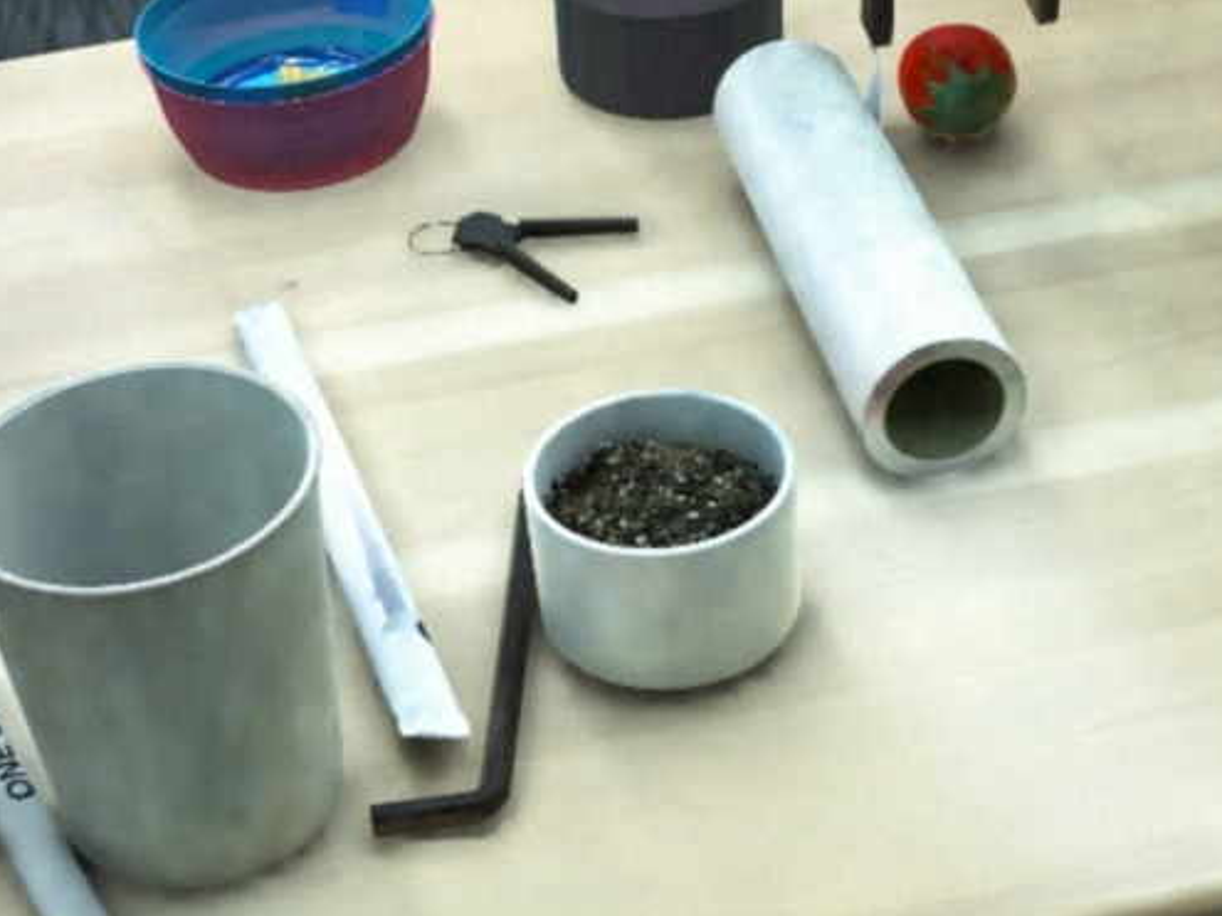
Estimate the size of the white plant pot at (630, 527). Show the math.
Physical size: about 9.3 cm
Opposite edges: (657, 390), (666, 688)
Apparent size = sqrt((666 - 657)^2 + (688 - 390)^2) = 298 px
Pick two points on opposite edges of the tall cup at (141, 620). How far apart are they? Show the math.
Physical size: about 14.4 cm
Opposite edges: (122, 365), (162, 888)
Apparent size = sqrt((162 - 122)^2 + (888 - 365)^2) = 525 px
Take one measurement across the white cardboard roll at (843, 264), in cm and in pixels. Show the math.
Physical size: about 5.3 cm
Opposite edges: (792, 289), (935, 222)
Apparent size = sqrt((935 - 792)^2 + (289 - 222)^2) = 158 px
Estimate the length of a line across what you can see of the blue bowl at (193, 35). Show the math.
Physical size: about 11.9 cm
Opposite edges: (136, 45), (431, 3)
Apparent size = sqrt((431 - 136)^2 + (45 - 3)^2) = 298 px
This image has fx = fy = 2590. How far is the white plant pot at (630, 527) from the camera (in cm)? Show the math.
Distance = focal length * physical size / apparent size = 2590 * 9.3 / 298 = 80.8 cm
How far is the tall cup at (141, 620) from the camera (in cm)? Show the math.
Distance = focal length * physical size / apparent size = 2590 * 14.4 / 525 = 71.0 cm
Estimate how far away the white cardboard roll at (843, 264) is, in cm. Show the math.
Distance = focal length * physical size / apparent size = 2590 * 5.3 / 158 = 86.9 cm
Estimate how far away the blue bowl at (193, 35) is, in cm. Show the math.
Distance = focal length * physical size / apparent size = 2590 * 11.9 / 298 = 103.4 cm
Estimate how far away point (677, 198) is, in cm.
98.4
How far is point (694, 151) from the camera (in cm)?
101.1
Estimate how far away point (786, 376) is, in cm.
88.3
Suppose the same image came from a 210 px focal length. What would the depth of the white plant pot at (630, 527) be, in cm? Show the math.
Distance = focal length * physical size / apparent size = 210 * 9.3 / 298 = 6.6 cm
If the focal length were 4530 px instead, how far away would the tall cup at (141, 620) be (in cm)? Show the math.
Distance = focal length * physical size / apparent size = 4530 * 14.4 / 525 = 124.3 cm
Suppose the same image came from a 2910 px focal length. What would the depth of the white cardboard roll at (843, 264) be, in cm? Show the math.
Distance = focal length * physical size / apparent size = 2910 * 5.3 / 158 = 97.6 cm
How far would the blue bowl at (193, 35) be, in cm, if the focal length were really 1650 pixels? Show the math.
Distance = focal length * physical size / apparent size = 1650 * 11.9 / 298 = 65.9 cm
